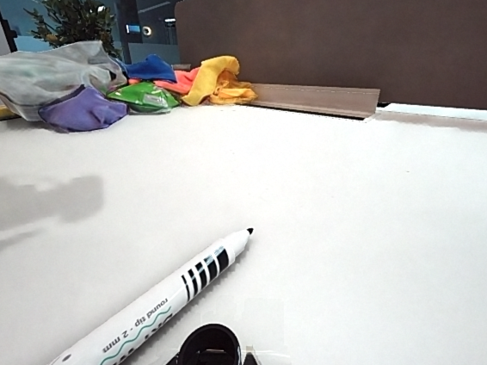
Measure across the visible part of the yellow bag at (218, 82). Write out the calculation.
True span ≈ 14.1 cm
Edge pixels: (217, 56), (219, 104)
Apparent span = √((219 − 217)² + (104 − 56)²) = 48 px
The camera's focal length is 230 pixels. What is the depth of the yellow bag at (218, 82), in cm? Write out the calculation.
Distance = focal length × true span / apparent span = 230 × 14.1 / 48 = 67.6 cm
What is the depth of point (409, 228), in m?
0.154
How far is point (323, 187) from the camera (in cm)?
20.8
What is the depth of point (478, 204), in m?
0.178
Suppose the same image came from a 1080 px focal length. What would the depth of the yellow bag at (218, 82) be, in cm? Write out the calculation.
Distance = focal length × true span / apparent span = 1080 × 14.1 / 48 = 317.2 cm
